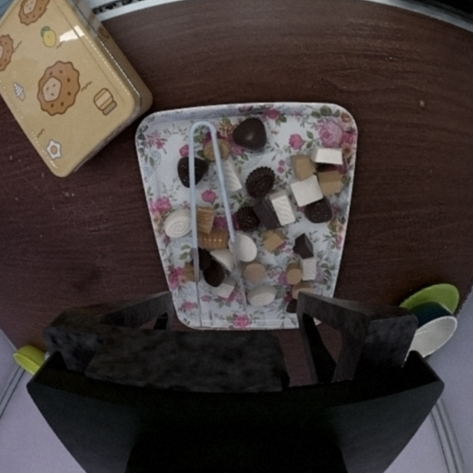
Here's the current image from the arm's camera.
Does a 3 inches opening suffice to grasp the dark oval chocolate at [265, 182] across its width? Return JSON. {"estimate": true}
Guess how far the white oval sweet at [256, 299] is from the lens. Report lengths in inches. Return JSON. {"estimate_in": 13.4}
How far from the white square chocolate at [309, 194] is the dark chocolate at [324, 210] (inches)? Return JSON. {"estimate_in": 0.9}
